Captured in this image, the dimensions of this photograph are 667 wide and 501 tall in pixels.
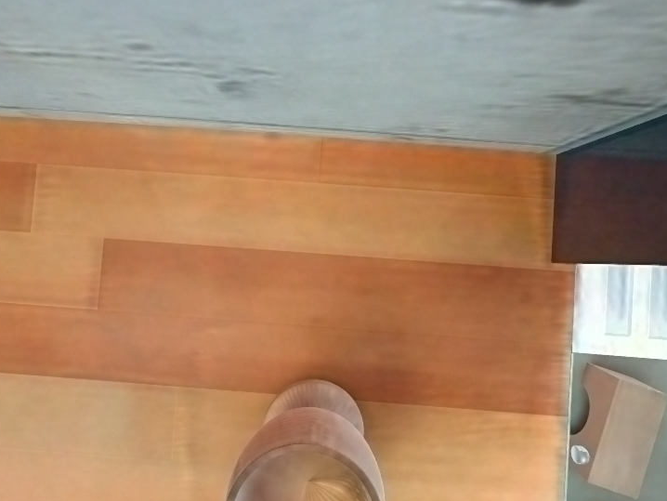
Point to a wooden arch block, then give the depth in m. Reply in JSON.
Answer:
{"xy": [617, 422], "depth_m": 0.240}

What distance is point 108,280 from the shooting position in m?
0.174

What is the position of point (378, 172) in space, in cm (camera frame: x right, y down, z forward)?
(1.9, -3.5, 17.2)

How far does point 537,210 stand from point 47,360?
21.6cm

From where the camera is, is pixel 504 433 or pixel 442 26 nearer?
pixel 442 26

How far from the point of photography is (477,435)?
17.7cm

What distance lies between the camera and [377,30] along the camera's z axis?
7.9 centimetres

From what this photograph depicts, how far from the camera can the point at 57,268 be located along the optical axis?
17.3 cm

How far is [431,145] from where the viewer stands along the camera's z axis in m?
0.171

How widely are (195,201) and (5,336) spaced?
0.323ft

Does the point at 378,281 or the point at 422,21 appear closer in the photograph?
the point at 422,21

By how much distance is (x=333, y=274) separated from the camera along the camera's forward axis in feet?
0.570

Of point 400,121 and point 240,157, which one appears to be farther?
point 240,157

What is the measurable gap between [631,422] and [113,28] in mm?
300

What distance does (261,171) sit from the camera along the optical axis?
0.563 ft

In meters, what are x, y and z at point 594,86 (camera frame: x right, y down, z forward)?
(0.064, -0.041, 0.099)

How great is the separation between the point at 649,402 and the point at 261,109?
262 mm

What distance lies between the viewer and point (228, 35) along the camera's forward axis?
0.280 feet
